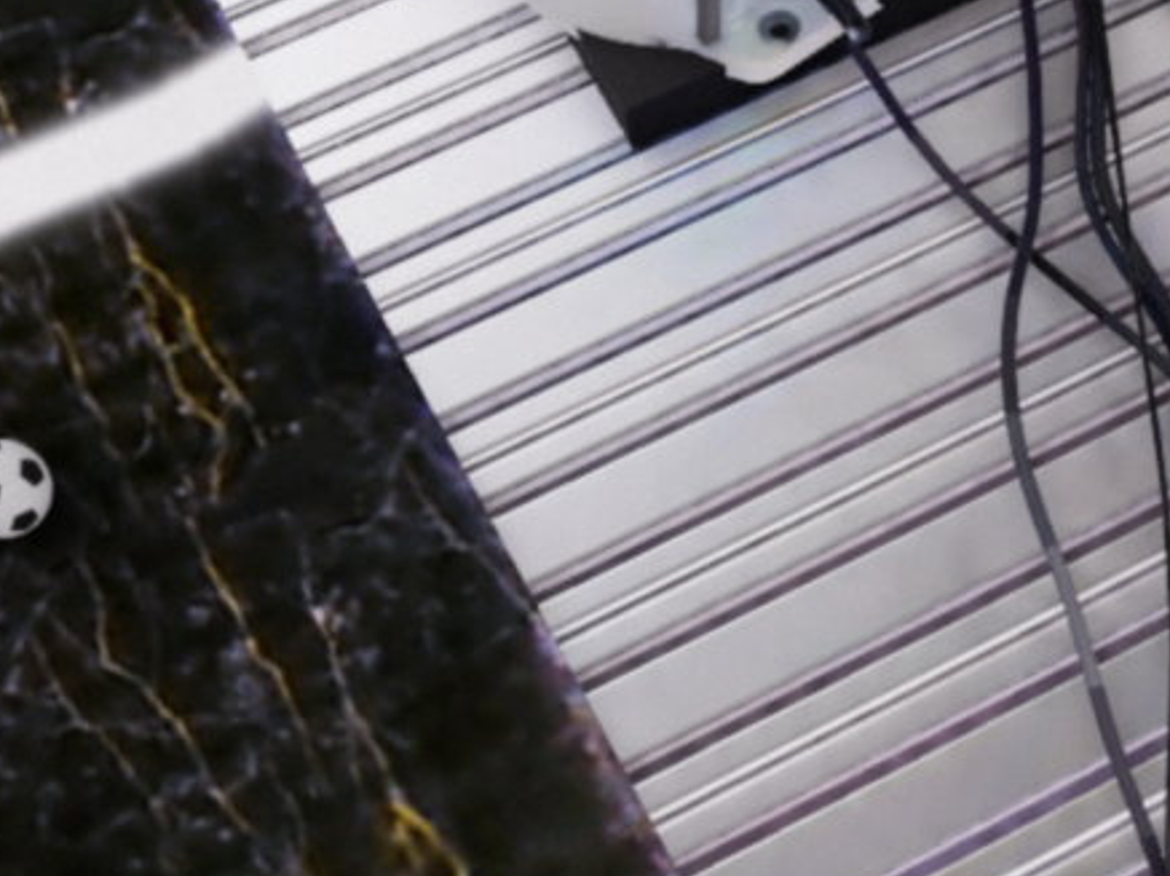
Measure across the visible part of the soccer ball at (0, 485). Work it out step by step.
Physical size ≈ 3.6 cm
Opposite edges: (0, 439), (0, 538)
Size in pixels = 538 − 439 = 99 px
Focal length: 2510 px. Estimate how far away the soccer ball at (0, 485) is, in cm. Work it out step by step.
Distance = focal length × physical size ÷ size in pixels = 2510 × 3.6 ÷ 99 = 91.3 cm
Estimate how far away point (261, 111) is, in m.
1.010
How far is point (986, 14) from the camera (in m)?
1.025
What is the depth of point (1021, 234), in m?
0.951
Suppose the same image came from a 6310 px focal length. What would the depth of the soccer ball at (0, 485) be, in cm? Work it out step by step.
Distance = focal length × physical size ÷ size in pixels = 6310 × 3.6 ÷ 99 = 229.5 cm
